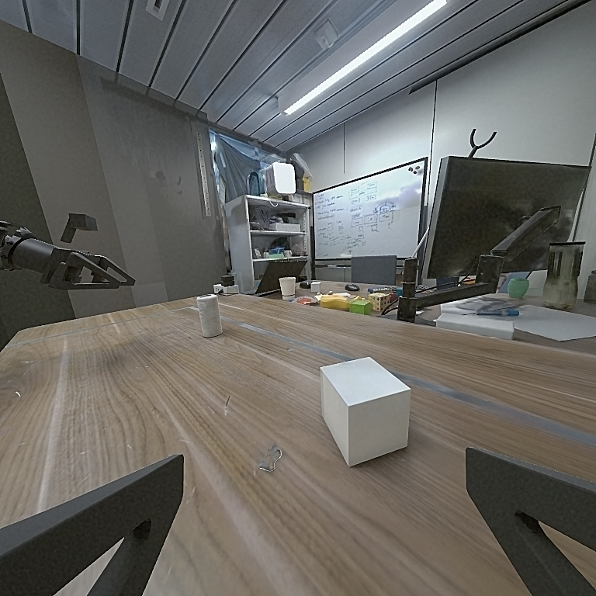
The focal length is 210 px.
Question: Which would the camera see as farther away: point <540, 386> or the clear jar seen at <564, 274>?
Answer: The clear jar seen at <564, 274> is the more distant one.

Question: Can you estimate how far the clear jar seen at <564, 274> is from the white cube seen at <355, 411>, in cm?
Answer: Close to 95.6 centimetres.

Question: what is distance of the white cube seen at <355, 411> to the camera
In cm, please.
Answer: The camera is 18.0 centimetres from the white cube seen at <355, 411>.

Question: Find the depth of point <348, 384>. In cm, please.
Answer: I'd estimate 20.5 centimetres.

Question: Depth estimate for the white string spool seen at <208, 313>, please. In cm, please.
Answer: Maybe 50.5 centimetres.

